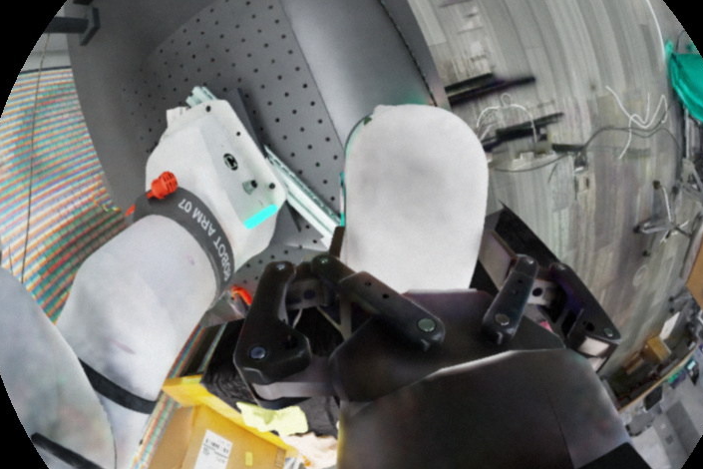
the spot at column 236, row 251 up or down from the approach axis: down
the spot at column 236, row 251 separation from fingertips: 18.1cm
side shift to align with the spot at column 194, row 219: left by 18.0cm
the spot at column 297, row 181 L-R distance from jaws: left by 12.3cm
